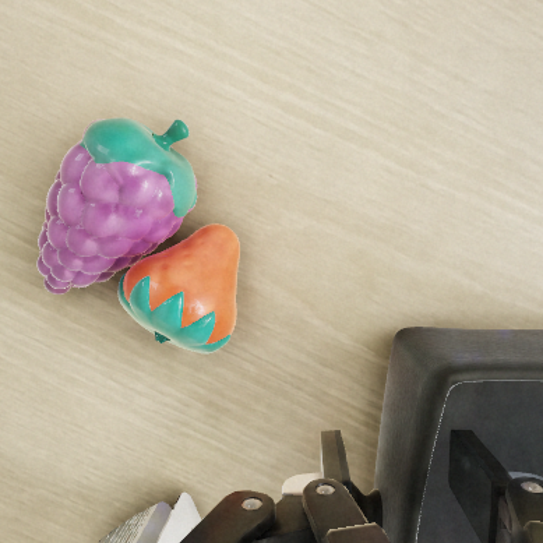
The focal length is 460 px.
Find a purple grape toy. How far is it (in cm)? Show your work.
Location: (127, 194)
Opposite edges: (115, 273), (119, 117)
Apparent span = √((119 − 115)² + (273 − 117)²) = 156 px
Real span ≈ 5.5 cm
Depth = focal length × real span ÷ apparent span = 460 × 5.5 ÷ 156 = 16.2 cm
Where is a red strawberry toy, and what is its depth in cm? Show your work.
Location: (197, 279)
Opposite edges: (167, 248), (220, 347)
Apparent span = √((220 − 167)² + (347 − 248)²) = 112 px
Real span ≈ 4.1 cm
Depth = focal length × real span ÷ apparent span = 460 × 4.1 ÷ 112 = 16.8 cm
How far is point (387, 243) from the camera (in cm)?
19.5
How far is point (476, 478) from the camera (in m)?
0.136
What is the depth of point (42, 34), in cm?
18.2
